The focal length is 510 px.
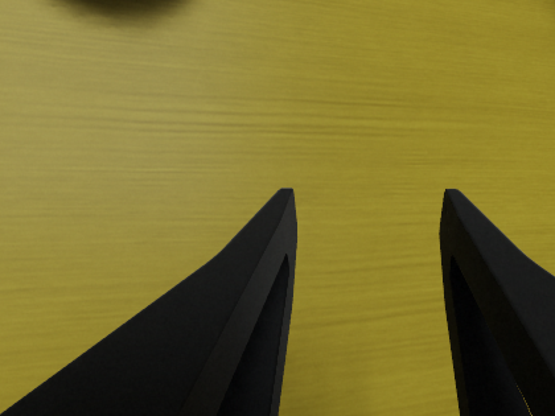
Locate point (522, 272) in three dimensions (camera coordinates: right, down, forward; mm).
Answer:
(37, 9, 72)

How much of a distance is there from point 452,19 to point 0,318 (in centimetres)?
30.2

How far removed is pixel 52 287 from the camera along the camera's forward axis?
259 millimetres

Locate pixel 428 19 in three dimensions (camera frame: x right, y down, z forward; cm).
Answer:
(10.1, -12.5, 31.4)

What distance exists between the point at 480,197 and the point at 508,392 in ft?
0.801

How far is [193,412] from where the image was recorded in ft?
0.191

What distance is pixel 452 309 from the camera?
0.102m

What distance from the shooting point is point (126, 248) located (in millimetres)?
267

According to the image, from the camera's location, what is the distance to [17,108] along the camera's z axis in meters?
0.259

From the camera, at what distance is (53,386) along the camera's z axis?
5.9 centimetres

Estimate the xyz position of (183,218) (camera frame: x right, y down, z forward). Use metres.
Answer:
(-0.045, 0.004, 0.274)

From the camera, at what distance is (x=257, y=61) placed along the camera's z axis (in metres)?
0.287

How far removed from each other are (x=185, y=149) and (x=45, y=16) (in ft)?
0.305

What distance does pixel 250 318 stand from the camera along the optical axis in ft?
0.261

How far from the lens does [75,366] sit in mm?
62
